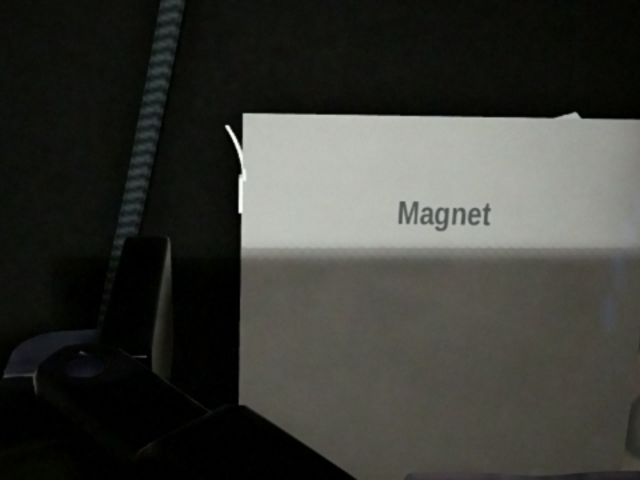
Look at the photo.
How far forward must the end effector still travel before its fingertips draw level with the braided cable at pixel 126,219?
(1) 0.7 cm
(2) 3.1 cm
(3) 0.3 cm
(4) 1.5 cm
(2)
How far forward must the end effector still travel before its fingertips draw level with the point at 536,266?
2.1 cm
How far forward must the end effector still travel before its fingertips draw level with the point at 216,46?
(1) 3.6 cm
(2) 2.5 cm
(1)
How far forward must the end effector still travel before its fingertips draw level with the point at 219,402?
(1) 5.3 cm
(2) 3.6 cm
(2)
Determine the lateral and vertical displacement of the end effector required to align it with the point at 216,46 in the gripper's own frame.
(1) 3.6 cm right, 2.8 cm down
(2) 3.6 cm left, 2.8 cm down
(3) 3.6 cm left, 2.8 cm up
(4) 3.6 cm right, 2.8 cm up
(3)
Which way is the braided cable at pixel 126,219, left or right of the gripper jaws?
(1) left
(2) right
(1)
